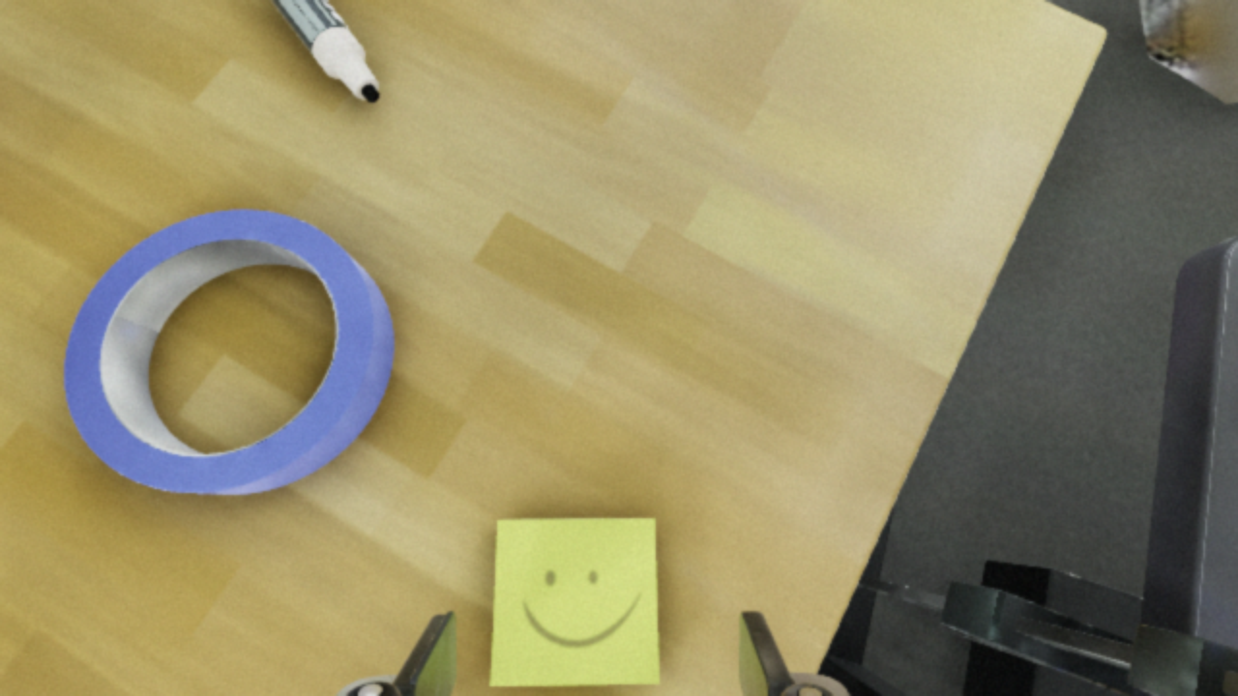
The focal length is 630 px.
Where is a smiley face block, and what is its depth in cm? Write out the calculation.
Pixel: (550, 615)
Opposite edges: (495, 602), (657, 602)
Size in the image = 657 - 495 = 162 px
Physical size ~ 5.2 cm
Distance = focal length * physical size / size in the image = 630 * 5.2 / 162 = 20.2 cm
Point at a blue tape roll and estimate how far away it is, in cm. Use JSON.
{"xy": [184, 263], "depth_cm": 22.9}
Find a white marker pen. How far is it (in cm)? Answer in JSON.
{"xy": [337, 60], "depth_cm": 25.3}
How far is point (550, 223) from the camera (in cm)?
25.4
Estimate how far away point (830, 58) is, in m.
0.275
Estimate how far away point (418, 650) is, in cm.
15.8
